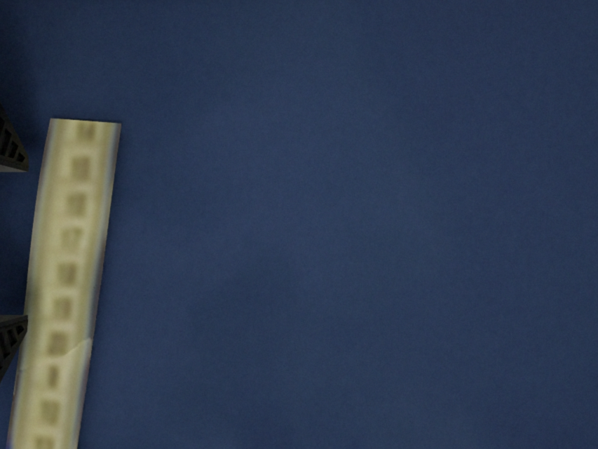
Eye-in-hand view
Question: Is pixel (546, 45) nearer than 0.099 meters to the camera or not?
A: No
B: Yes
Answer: A

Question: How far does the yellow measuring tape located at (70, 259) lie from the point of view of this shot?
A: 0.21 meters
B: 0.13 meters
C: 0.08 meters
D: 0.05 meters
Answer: A

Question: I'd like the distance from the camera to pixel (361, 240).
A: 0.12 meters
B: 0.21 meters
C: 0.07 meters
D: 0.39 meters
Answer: B

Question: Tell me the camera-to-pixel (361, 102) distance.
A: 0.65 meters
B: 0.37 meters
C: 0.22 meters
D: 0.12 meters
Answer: C

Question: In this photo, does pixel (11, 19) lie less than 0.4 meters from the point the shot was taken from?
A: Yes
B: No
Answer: A

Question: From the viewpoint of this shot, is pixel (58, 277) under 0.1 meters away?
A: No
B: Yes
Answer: A

